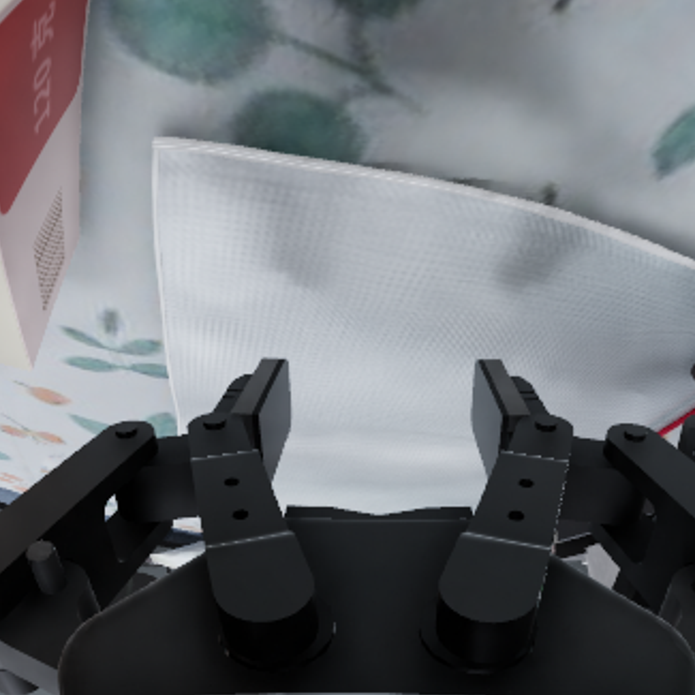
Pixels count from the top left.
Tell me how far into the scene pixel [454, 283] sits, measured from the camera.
16.4 centimetres
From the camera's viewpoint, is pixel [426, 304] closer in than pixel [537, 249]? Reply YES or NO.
NO
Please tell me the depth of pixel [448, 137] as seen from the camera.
12.1 centimetres
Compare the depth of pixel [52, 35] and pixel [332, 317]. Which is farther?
pixel [332, 317]
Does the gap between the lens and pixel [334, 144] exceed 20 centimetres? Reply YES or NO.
NO
